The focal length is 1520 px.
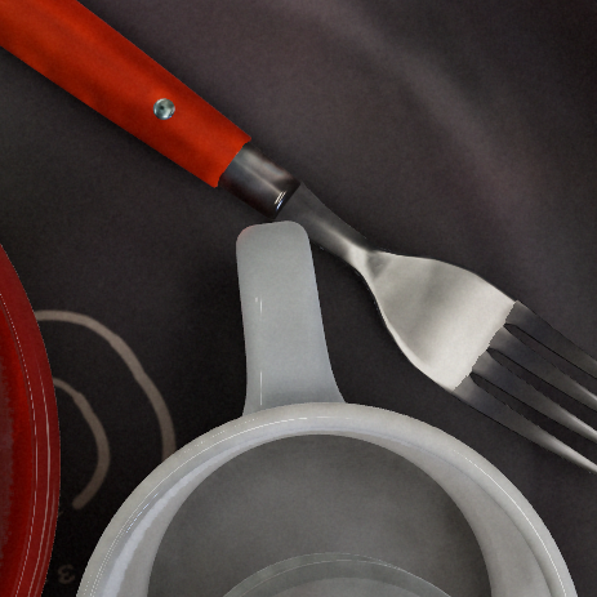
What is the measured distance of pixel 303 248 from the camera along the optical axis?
26.8 cm

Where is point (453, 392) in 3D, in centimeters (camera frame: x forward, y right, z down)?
(33.9, 3.4, 2.1)

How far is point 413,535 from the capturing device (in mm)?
332

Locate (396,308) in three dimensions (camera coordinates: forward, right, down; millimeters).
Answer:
(339, 22, 2)

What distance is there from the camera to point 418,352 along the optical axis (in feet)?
1.114

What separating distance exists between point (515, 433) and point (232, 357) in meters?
0.065

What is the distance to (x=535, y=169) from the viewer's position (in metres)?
0.338

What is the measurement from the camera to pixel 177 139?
0.337 meters

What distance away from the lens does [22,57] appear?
13.45 inches

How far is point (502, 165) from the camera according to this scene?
1.120 feet

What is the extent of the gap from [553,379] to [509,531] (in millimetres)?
84

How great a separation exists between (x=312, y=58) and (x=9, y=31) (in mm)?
70

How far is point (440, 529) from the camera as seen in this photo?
13.07 inches

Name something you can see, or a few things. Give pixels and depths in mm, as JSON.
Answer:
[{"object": "red handled utensil", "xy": [29, 14], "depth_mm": 338}]
